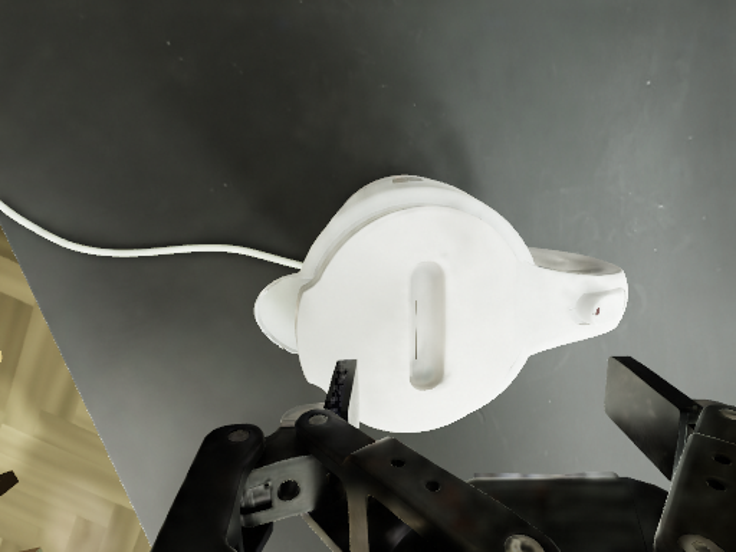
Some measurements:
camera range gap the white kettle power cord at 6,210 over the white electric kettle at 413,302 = 0.19m
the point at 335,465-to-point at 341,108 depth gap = 0.27m
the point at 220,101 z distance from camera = 0.37m
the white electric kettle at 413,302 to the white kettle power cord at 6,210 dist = 0.40m
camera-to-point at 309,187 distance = 0.38m
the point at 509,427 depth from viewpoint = 0.42m
